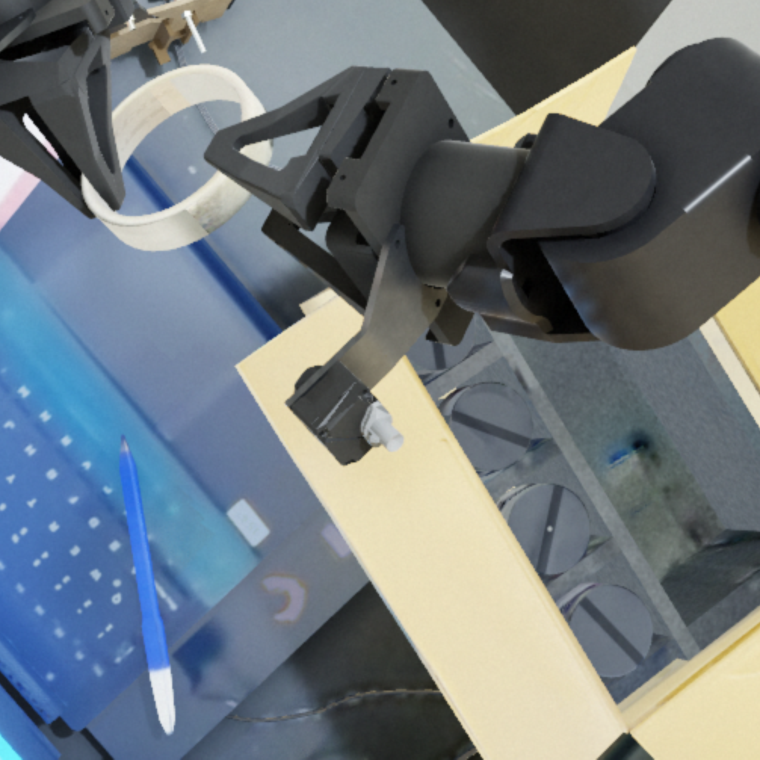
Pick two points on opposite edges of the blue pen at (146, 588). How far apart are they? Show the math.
Physical size ≈ 16.5 cm
Edges: (123, 434), (169, 734)
Apparent size = √((169 - 123)² + (734 - 434)²) = 304 px
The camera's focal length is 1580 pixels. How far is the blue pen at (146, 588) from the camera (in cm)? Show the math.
Depth = focal length · physical size / apparent size = 1580 · 16.5 / 304 = 85.8 cm
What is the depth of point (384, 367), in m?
0.588
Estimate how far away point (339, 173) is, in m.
0.574
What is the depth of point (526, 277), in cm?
57.2
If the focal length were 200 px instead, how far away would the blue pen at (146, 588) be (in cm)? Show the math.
Depth = focal length · physical size / apparent size = 200 · 16.5 / 304 = 10.9 cm
